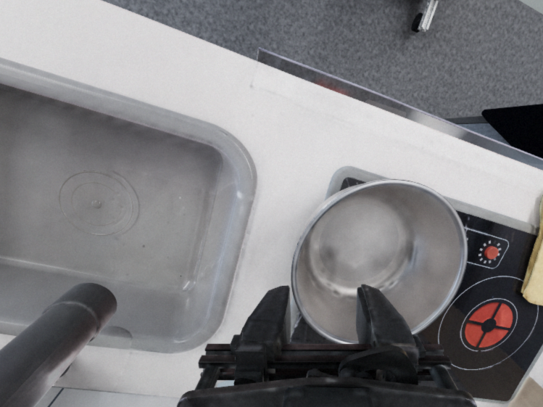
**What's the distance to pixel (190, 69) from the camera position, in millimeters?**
180 mm

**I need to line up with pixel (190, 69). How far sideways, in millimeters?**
left: 82 mm

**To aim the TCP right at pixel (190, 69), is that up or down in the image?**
up

